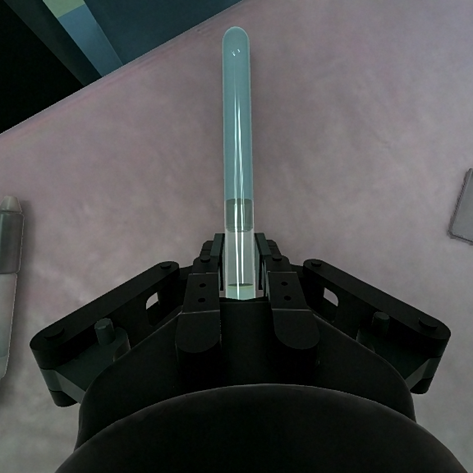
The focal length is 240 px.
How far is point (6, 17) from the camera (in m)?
0.227
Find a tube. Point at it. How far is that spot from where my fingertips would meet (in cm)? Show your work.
Where the fingertips would meet: pixel (239, 250), depth: about 15.8 cm
Tube: pixel (233, 84), depth: about 15.7 cm
Ahead = object depth - fingertip depth = 15.7 - 15.8 = -0.1 cm
Right of the fingertips: about -0.4 cm
Down from the fingertips: about -10.9 cm
Distance = sqrt(ahead^2 + right^2 + down^2) = sqrt((-0.1)^2 + (-0.4)^2 + (-10.9)^2) = 10.9 cm
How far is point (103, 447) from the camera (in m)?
0.029
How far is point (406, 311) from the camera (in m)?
0.083
